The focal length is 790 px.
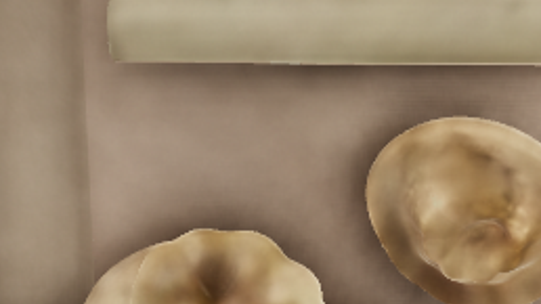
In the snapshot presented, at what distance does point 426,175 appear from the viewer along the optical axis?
0.108m

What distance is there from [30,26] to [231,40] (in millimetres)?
30

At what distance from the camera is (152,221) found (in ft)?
0.389

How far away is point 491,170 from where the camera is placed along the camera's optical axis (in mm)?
106

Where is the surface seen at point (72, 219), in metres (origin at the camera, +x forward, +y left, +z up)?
(0.119, 0.031, -0.010)

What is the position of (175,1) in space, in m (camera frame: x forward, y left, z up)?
(0.109, 0.013, 0.020)

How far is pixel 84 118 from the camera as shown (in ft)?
0.378

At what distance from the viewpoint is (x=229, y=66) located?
11.5 cm

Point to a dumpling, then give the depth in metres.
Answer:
[500,229], 0.108 metres

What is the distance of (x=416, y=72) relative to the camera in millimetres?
117

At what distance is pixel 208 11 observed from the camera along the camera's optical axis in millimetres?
109

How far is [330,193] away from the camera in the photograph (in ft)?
0.393
